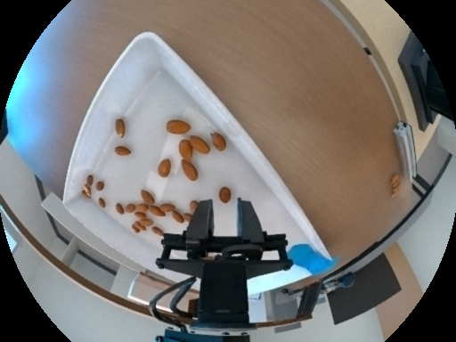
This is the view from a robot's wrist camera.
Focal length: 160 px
Input: vertical offset, wrist-cam image, gripper line to the surface at (300, 124)
[A] down by 8 cm
[B] up by 8 cm
Output: B
Input: how much to move the arm left or right and up or down so it lines up with the surface at (290, 36)
[A] right by 5 cm, then down by 15 cm
[B] left by 5 cm, then down by 15 cm
[C] right by 5 cm, then up by 15 cm
[D] left by 5 cm, then up by 15 cm
Output: C
Input: So is the surface at (300, 124) left of the fingers, or right of them?
[A] left
[B] right
Output: B
